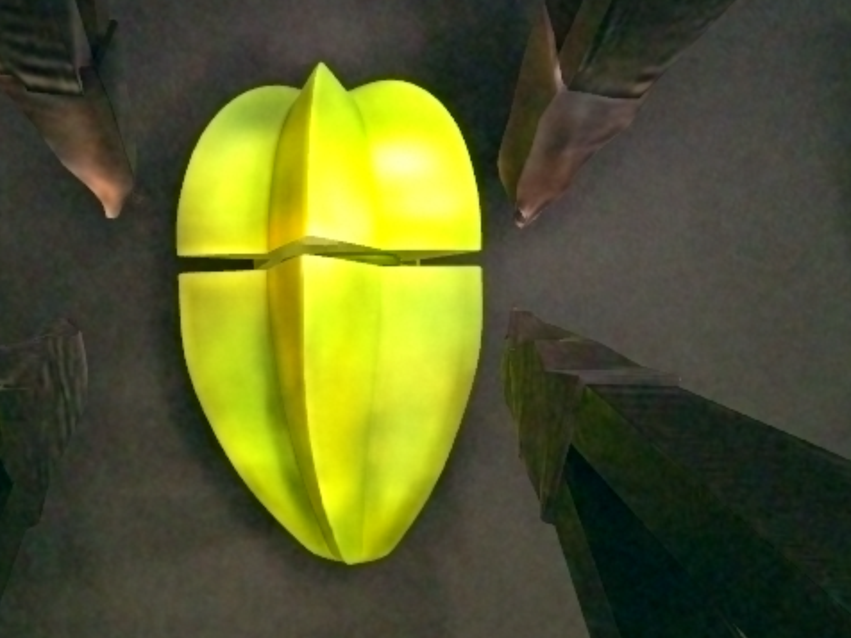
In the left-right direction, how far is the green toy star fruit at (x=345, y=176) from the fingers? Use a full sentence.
The off-center distance of the green toy star fruit at (x=345, y=176) from the gripper centerline is 0.008 m right.
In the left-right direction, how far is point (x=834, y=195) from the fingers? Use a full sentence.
The off-center distance of point (x=834, y=195) from the gripper centerline is 0.106 m right.
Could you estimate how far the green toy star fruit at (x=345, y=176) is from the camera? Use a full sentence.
Seen from the camera, the green toy star fruit at (x=345, y=176) lies at a depth of 0.120 m.
